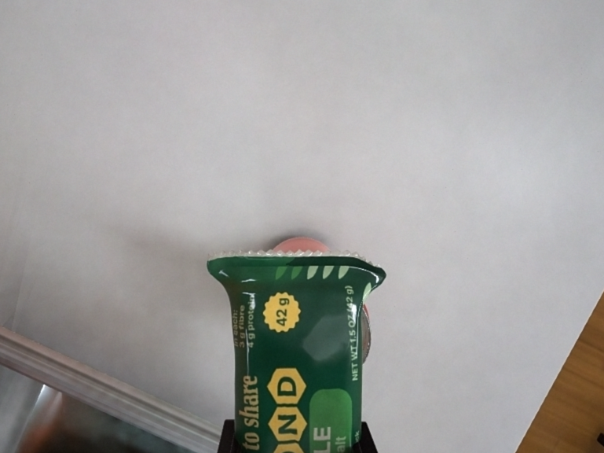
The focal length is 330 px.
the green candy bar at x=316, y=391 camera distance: 9.7 centimetres
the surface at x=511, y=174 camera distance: 25.2 centimetres
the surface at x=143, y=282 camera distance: 24.7 centimetres
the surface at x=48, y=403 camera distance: 37.2 centimetres
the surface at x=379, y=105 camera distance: 23.9 centimetres
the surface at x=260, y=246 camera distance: 24.8 centimetres
